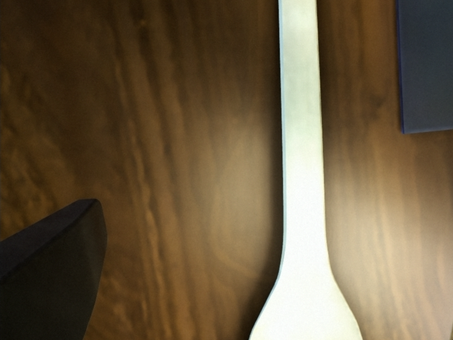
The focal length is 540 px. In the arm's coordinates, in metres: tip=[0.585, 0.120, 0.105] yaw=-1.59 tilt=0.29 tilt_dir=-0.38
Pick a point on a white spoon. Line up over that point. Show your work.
White spoon: at (315, 312)
Where the gripper would land: (283, 176)
Gap right in the picture ≈ 0.009 m
Gap up in the picture ≈ -0.043 m
Picture right, in the arm's axes = (cos(yaw), sin(yaw)) = (cos(-1.59), sin(-1.59)) = (-0.019, -1.000)
Picture up, in the arm's axes = (-sin(yaw), cos(yaw)) = (1.000, -0.019)
Move = gap right * picture right + gap up * picture up = 0.009 * (-0.019, -1.000) + (-0.043) * (1.000, -0.019) = (-0.043, -0.008) m
Goal = tip + move = (0.585, 0.120) + (-0.043, -0.008) = (0.542, 0.112) m
Distance to move = sqrt((-0.043)^2 + (-0.008)^2) = 0.044 m
Lined up before the move (within 0.02 m)? 0.044 >= 0.02, so no
